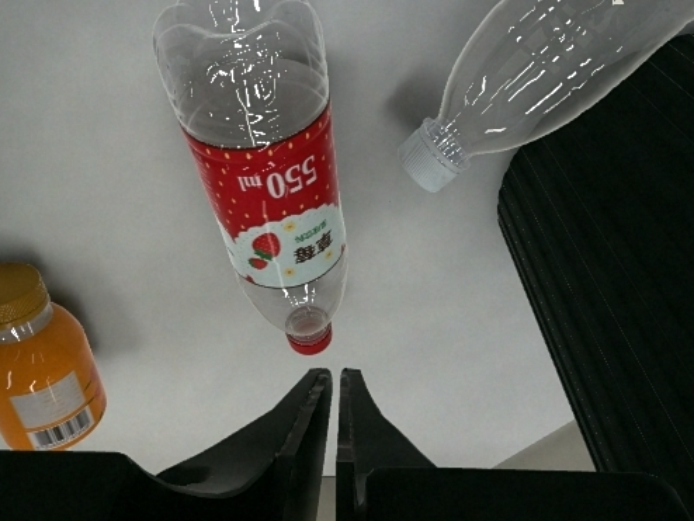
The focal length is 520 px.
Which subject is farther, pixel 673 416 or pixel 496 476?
pixel 673 416

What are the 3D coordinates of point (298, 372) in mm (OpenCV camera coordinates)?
(-43, 101, 468)

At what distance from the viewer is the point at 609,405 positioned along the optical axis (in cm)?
22.4

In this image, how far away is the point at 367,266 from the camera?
37.0 centimetres

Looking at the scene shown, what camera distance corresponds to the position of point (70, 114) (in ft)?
0.80

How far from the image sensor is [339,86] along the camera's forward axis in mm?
258

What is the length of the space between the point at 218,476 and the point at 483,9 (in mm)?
238

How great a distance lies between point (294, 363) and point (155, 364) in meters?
0.11

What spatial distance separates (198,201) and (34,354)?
12.6cm

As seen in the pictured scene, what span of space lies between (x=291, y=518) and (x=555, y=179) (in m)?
0.24

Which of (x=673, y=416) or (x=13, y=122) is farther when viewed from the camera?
(x=13, y=122)

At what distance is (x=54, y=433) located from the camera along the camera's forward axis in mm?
326

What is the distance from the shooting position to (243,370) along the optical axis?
0.45 meters

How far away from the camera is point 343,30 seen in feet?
0.78

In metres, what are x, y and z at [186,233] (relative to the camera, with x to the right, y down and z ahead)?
(-0.096, -0.016, 0.315)

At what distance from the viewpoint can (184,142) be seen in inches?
10.49

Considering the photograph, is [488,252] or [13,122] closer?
[13,122]
